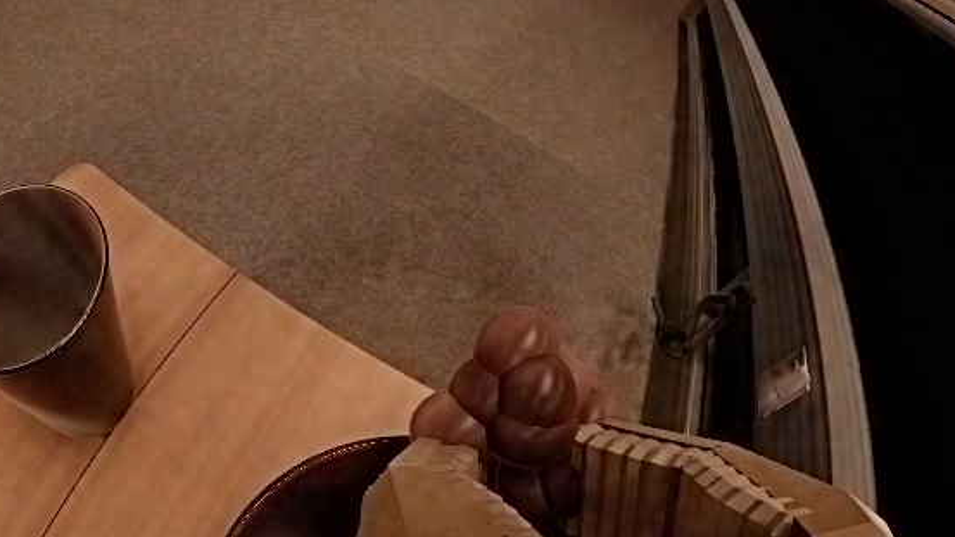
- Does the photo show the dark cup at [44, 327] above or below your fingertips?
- Above
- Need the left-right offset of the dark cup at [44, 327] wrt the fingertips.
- 21.7 cm to the left
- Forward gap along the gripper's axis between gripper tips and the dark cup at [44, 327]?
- 2.0 cm
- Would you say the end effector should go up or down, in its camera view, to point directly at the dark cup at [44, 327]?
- Up
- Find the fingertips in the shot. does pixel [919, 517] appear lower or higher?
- Lower
